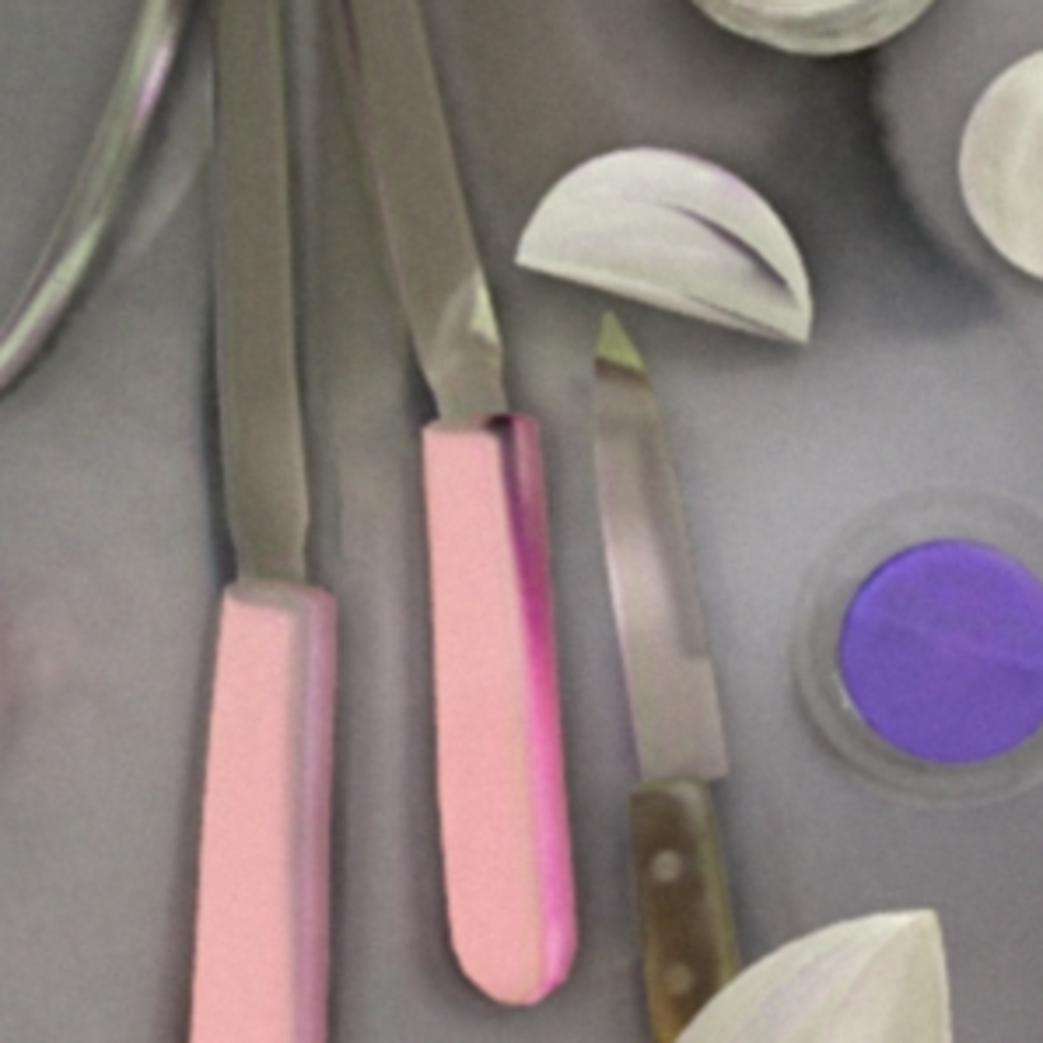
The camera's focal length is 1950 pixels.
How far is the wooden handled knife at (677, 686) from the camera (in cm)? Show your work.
Real size ≈ 1.7 cm
Edge pixels: (626, 691), (713, 683)
Size in pixels = √((713 − 626)² + (691 − 683)²) = 87 px
Depth = focal length × real size / size in pixels = 1950 × 1.7 / 87 = 38.1 cm
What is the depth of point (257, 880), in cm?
37.3
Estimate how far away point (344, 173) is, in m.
0.37
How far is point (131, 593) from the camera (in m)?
0.39
